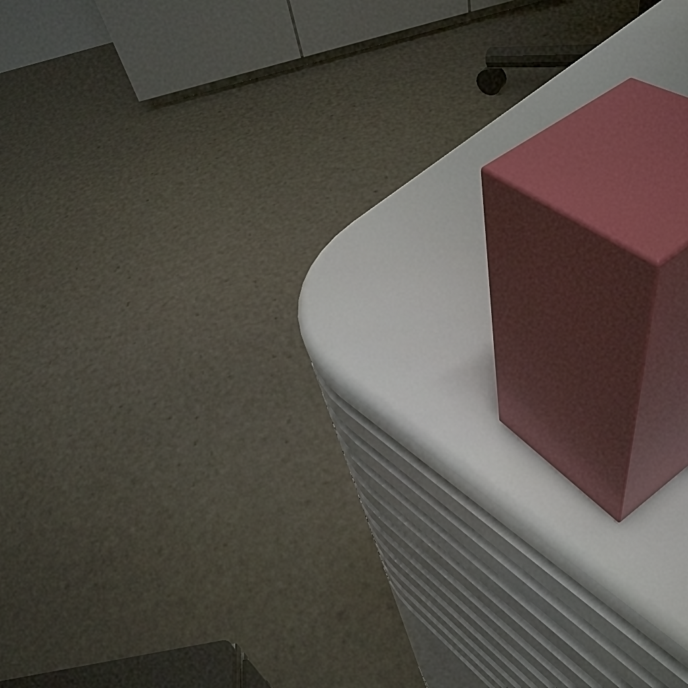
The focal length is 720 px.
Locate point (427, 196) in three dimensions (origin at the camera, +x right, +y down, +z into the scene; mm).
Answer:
(35, -61, 297)

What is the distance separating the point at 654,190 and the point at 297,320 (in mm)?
1016

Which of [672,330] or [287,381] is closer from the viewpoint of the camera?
[672,330]

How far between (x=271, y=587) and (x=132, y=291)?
2.117 feet

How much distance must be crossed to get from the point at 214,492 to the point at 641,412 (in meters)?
0.851

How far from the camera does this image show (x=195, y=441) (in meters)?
1.015

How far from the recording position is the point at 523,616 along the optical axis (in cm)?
24.1

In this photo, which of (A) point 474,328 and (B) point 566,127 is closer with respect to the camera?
(B) point 566,127

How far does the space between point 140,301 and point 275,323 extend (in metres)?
0.271

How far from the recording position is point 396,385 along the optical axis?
0.232 metres

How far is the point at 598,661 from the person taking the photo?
0.218m

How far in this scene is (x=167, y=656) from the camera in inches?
20.93

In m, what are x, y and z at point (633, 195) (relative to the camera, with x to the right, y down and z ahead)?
(0.054, -0.028, 0.134)

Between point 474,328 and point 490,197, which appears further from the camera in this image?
point 474,328

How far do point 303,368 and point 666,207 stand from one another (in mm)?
948

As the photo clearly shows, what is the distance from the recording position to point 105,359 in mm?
1171

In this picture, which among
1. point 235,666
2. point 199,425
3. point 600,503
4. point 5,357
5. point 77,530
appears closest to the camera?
point 600,503

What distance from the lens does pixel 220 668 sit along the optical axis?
0.518m

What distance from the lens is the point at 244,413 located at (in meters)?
1.033

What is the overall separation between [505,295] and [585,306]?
0.027 m

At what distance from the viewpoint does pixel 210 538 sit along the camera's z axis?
904mm

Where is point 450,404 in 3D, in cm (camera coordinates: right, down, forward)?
(3.3, 1.9, 22.3)

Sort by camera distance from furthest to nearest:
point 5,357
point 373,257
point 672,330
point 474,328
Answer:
point 5,357 → point 373,257 → point 474,328 → point 672,330
